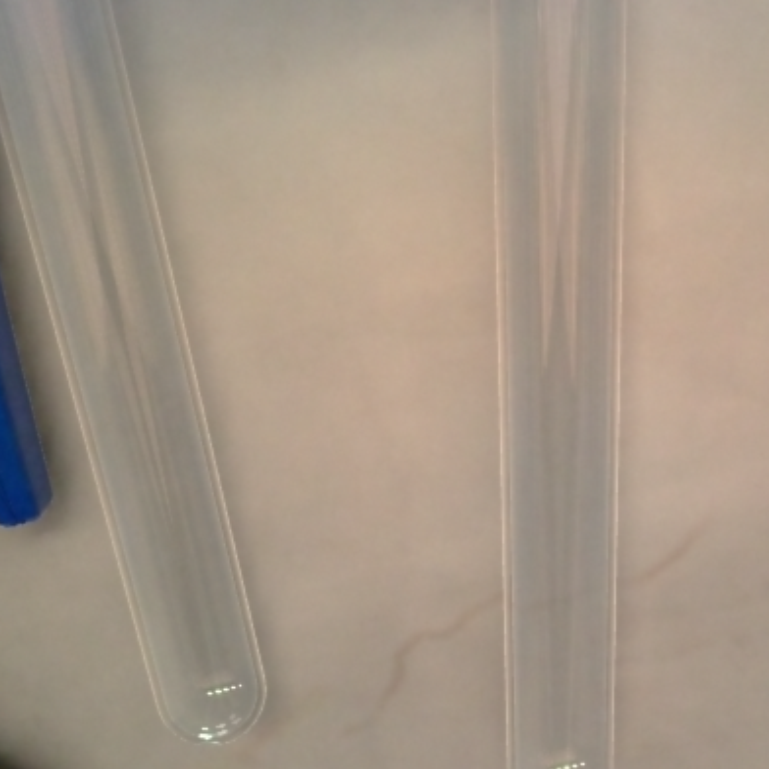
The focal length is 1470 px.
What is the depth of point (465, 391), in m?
0.170
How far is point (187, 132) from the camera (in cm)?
15.9
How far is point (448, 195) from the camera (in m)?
0.161
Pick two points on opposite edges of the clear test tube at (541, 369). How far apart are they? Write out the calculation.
True size ≈ 1.3 cm
Edges: (498, 369), (619, 369)
Size in pixels = 619 − 498 = 121 px
